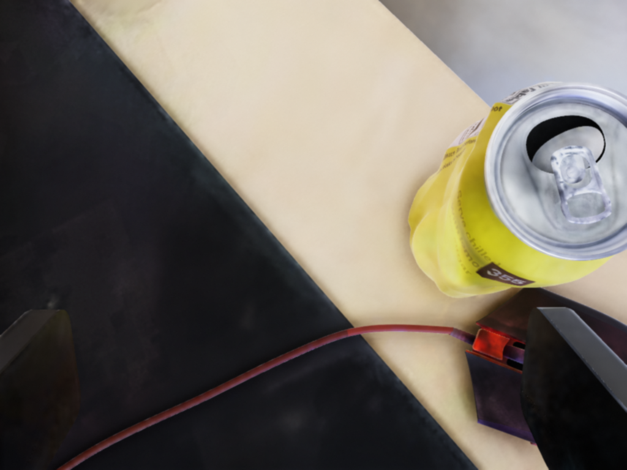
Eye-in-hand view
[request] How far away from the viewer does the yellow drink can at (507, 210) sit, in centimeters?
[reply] 17.7 centimeters
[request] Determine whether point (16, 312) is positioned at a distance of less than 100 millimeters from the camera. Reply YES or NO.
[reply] NO
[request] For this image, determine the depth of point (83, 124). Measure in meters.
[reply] 0.290 meters
